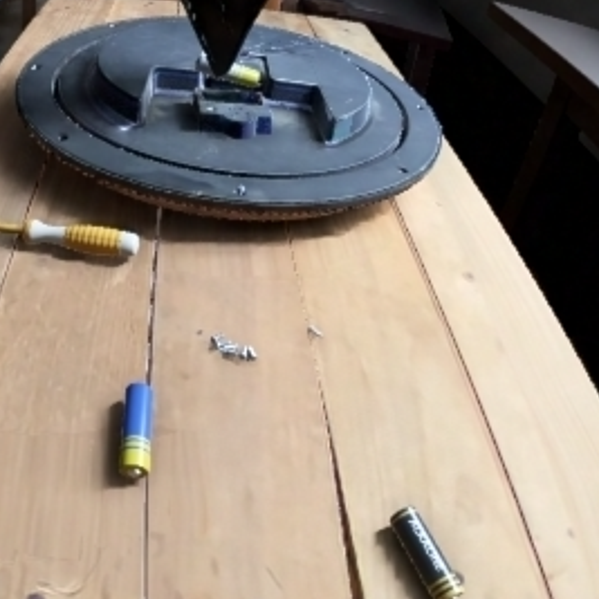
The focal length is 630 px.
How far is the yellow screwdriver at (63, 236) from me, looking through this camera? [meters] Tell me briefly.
Relative to the camera, the yellow screwdriver at (63, 236) sits at a depth of 0.377 meters.

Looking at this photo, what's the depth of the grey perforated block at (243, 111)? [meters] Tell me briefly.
The grey perforated block at (243, 111) lies at roughly 0.468 meters from the camera.

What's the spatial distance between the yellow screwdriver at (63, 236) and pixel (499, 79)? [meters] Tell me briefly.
The distance from the yellow screwdriver at (63, 236) to pixel (499, 79) is 1.312 meters.

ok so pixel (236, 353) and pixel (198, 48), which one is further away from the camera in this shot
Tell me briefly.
Checking pixel (236, 353) against pixel (198, 48), the farther from the camera turns out to be pixel (198, 48).

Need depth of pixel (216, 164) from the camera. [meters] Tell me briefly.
The distance from the camera to pixel (216, 164) is 0.431 meters.

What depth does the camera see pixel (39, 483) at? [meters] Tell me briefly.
Pixel (39, 483) has a depth from the camera of 0.266 meters.

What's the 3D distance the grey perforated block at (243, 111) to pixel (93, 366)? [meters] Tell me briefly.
The distance of the grey perforated block at (243, 111) from pixel (93, 366) is about 0.243 meters.

